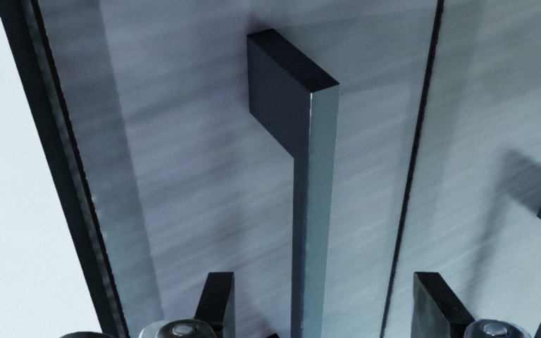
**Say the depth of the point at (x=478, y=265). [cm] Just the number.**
44.1

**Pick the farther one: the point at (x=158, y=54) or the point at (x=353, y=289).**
point at (x=353, y=289)

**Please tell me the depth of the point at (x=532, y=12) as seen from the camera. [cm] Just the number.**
30.3

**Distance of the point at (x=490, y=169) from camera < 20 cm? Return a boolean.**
False

